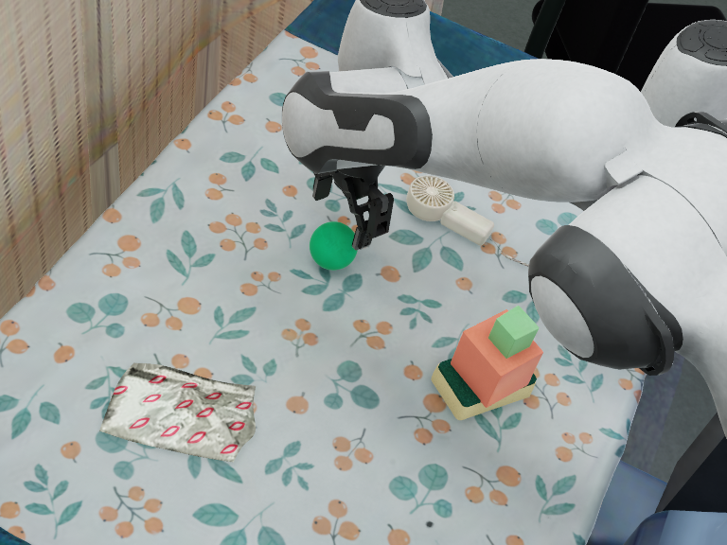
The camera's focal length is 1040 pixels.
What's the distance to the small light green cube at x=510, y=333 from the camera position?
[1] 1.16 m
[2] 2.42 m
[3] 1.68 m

1

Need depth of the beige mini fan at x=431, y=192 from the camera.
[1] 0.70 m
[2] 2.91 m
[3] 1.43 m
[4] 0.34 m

3

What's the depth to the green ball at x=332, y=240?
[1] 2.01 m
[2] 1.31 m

2

